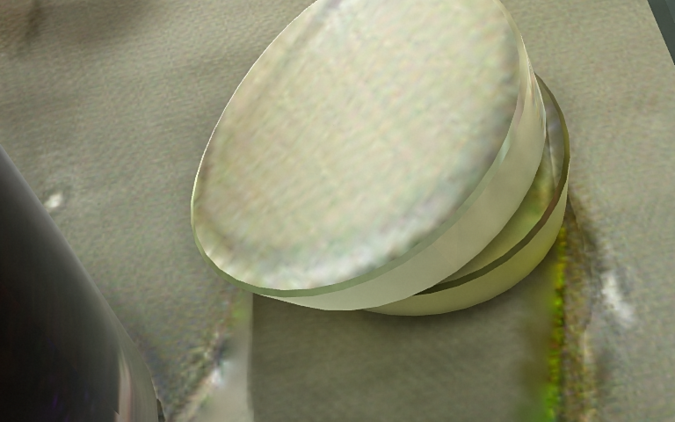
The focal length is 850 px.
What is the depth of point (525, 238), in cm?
14.7
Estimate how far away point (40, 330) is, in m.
0.10
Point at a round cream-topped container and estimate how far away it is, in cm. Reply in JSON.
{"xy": [425, 133], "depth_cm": 13.4}
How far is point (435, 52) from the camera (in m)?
0.14
